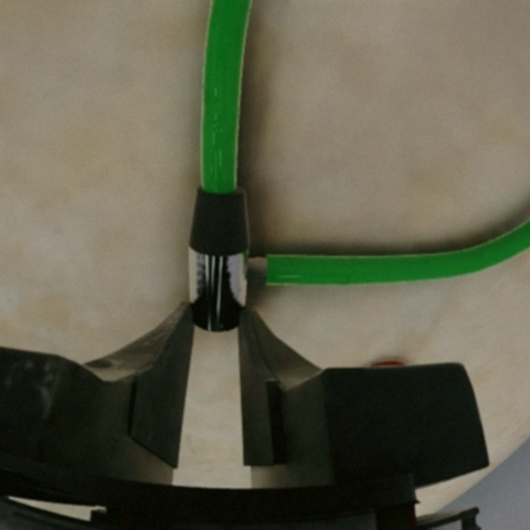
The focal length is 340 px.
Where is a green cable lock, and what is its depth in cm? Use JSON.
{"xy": [214, 275], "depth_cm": 12.2}
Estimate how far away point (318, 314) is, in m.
0.159
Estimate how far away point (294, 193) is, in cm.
13.2
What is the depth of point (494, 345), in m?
0.177
